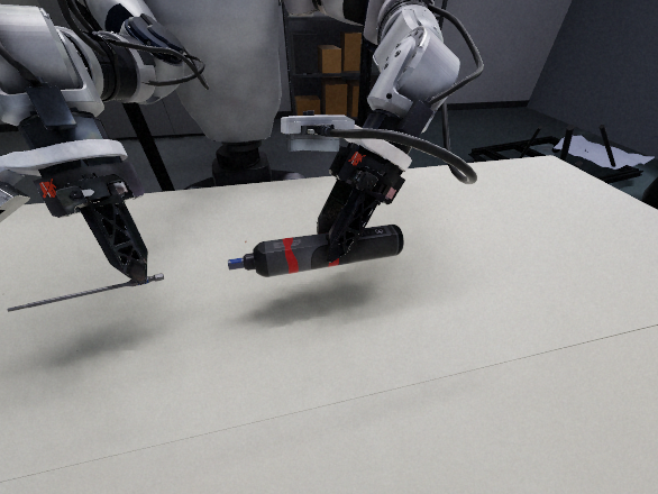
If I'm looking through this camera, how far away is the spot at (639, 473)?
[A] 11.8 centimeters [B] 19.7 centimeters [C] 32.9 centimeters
[B]
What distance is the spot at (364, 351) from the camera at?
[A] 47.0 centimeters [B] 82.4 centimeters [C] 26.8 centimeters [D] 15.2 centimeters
[C]
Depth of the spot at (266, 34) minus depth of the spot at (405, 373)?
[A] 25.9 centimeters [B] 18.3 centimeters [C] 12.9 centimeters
[B]
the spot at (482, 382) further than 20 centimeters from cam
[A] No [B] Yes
[B]
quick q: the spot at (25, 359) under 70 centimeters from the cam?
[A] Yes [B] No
[A]
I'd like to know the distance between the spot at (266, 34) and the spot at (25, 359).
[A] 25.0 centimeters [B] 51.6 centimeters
[B]
